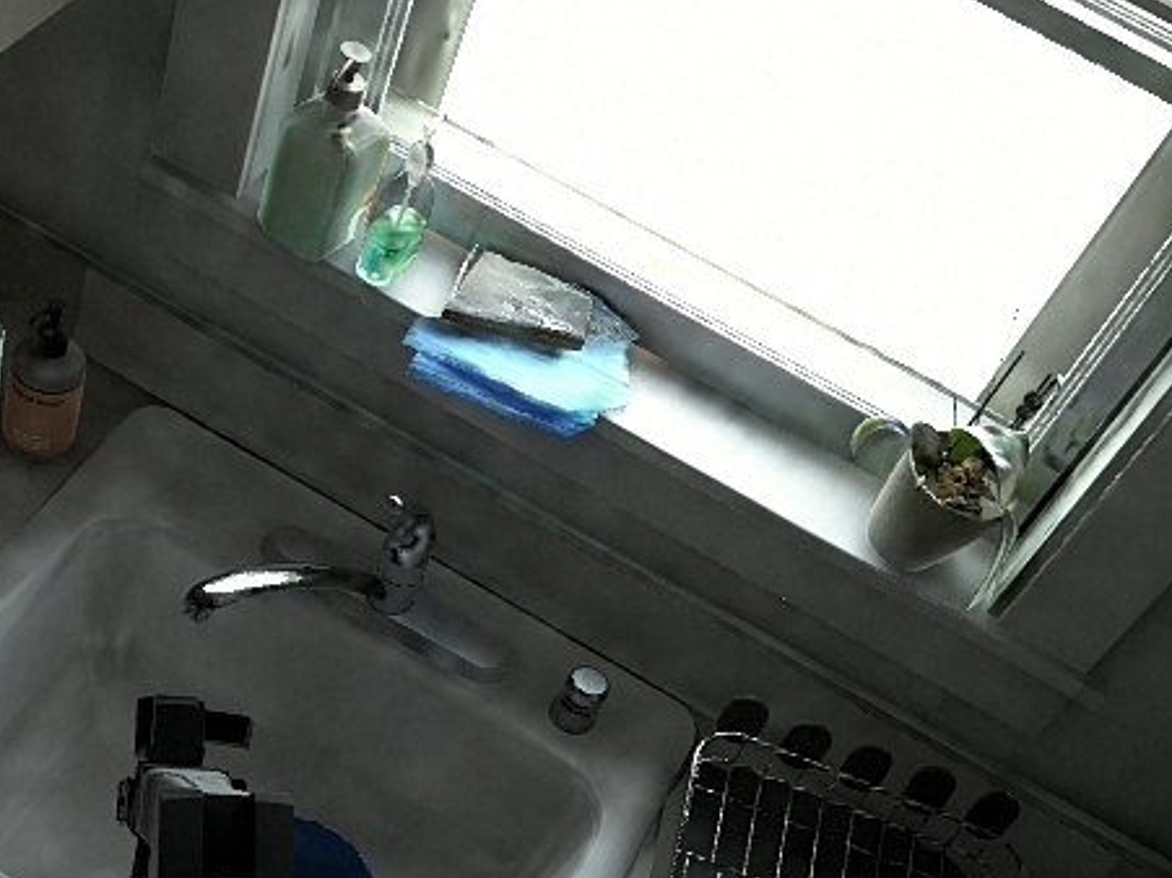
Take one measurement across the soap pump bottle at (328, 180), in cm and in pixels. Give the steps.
Physical size: about 9.5 cm
Opposite edges: (270, 161), (373, 195)
Apparent size = sqrt((373 - 270)^2 + (195 - 161)^2) = 108 px
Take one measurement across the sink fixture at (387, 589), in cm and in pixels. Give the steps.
Physical size: about 25.2 cm
Opposite edges: (275, 527), (509, 657)
Apparent size = sqrt((509 - 275)^2 + (657 - 527)^2) = 268 px
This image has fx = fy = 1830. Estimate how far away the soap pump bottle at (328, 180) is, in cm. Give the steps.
Depth = focal length * physical size / apparent size = 1830 * 9.5 / 108 = 161.0 cm
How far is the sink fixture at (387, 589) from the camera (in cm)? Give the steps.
Depth = focal length * physical size / apparent size = 1830 * 25.2 / 268 = 172.1 cm
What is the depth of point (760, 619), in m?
1.709
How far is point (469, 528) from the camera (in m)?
1.774
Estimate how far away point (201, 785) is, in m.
1.288
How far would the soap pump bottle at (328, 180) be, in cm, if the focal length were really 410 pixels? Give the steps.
Depth = focal length * physical size / apparent size = 410 * 9.5 / 108 = 36.1 cm
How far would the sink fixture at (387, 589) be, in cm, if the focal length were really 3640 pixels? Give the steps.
Depth = focal length * physical size / apparent size = 3640 * 25.2 / 268 = 342.3 cm
